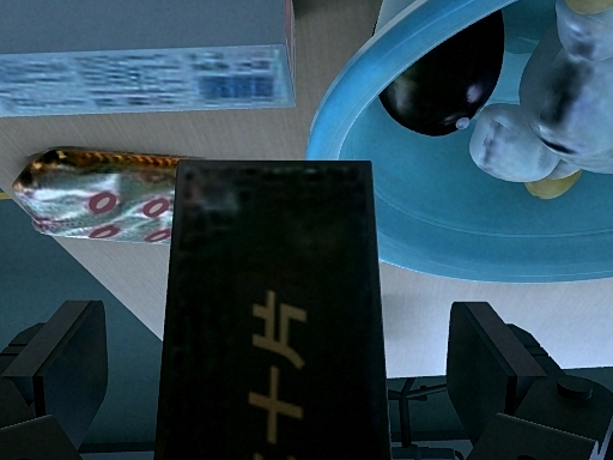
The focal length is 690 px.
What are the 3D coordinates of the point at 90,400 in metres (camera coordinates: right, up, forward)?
(-0.042, -0.033, 0.136)

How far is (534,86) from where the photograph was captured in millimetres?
252

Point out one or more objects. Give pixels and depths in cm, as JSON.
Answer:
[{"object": "gold snack bag", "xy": [107, 205], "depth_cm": 42.0}]

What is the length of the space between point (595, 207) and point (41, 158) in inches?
12.31

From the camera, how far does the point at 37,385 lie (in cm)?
10.9

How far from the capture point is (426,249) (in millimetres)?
340

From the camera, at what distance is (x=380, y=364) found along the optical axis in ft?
0.47

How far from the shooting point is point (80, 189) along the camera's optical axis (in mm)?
412

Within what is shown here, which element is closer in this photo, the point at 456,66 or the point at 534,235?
the point at 456,66

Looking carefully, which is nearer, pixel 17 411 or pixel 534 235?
pixel 17 411

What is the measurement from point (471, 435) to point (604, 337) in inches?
28.73

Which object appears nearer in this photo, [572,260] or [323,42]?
[323,42]

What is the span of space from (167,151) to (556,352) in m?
0.62

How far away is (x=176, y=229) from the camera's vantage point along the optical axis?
0.504 ft

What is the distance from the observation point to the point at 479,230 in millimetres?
355

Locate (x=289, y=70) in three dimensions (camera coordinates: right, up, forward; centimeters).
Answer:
(-0.7, 6.2, 26.7)

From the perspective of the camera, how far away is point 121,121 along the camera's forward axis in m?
0.38

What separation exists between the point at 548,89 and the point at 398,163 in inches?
3.76
